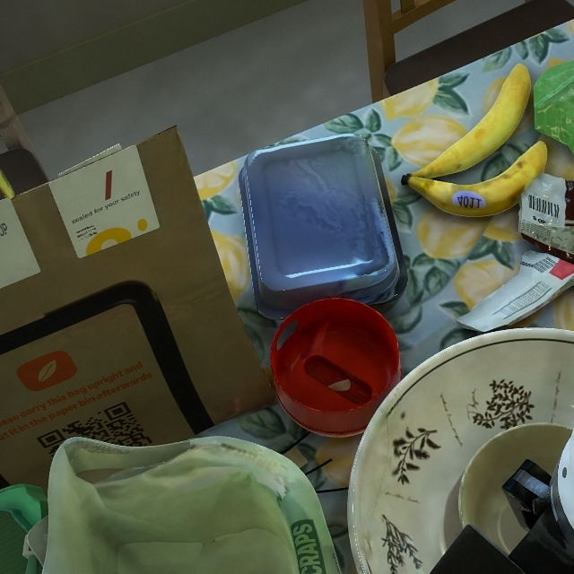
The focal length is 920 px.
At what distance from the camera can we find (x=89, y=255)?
2.149 ft

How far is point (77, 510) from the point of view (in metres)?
0.619

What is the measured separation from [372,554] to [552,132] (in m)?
0.508

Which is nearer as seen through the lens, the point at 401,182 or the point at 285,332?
the point at 285,332

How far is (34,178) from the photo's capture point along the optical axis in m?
1.481

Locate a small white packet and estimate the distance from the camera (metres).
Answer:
(541, 285), 0.910 metres

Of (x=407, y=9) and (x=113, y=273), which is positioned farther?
(x=407, y=9)

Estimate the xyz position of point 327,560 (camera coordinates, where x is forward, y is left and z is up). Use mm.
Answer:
(619, -27, -184)

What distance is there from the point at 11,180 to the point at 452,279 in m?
0.825

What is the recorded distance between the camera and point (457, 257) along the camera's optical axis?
0.960m

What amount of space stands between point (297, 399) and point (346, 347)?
72mm

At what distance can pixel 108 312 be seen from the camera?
706mm

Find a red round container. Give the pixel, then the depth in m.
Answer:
(329, 326), 0.911 m

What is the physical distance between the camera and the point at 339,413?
81.1 centimetres

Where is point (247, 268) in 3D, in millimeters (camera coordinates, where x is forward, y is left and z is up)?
(984, 42, 20)

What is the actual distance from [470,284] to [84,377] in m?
0.408

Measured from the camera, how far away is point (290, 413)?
2.830 ft

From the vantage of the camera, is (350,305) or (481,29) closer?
(350,305)

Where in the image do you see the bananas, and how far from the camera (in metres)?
(508, 103), 1.019 metres

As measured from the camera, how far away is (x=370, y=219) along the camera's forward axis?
913mm
